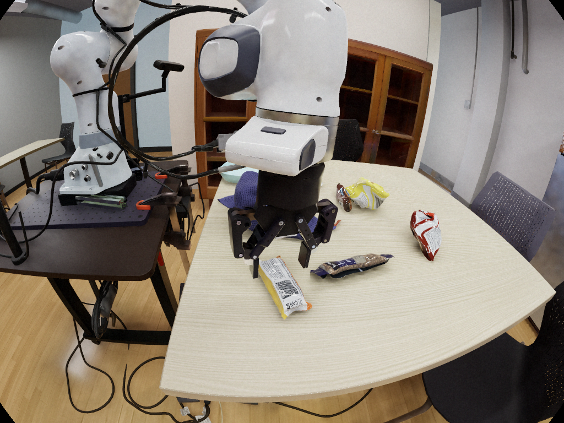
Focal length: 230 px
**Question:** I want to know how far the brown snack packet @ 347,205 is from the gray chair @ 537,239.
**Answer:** The gray chair @ 537,239 lies at a distance from the brown snack packet @ 347,205 of about 0.873 meters.

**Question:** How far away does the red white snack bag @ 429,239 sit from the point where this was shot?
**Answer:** The red white snack bag @ 429,239 sits 0.433 meters from the camera.

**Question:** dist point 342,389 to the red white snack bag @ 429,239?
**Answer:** A string stretched from point 342,389 to the red white snack bag @ 429,239 would measure 0.361 meters.

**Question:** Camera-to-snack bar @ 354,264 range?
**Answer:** The camera is separated from the snack bar @ 354,264 by 0.376 meters.

